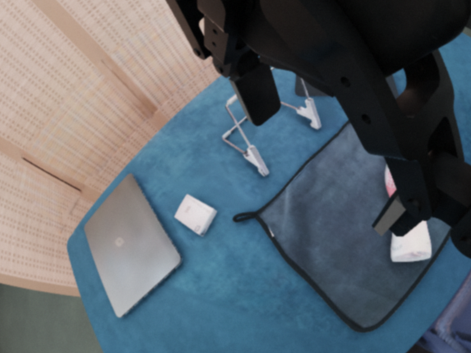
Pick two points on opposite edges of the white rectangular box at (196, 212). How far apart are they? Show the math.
True span ≈ 5.4 cm
Edge pixels: (188, 226), (202, 202)
Apparent span = √((202 - 188)² + (226 - 202)²) = 28 px
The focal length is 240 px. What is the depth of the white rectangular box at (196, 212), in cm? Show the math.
Distance = focal length × true span / apparent span = 240 × 5.4 / 28 = 46.3 cm
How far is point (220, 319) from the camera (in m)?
0.377
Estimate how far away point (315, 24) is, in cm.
2.9
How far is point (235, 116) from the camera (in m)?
0.521
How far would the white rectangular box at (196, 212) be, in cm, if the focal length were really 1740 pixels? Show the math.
Distance = focal length × true span / apparent span = 1740 × 5.4 / 28 = 335.6 cm
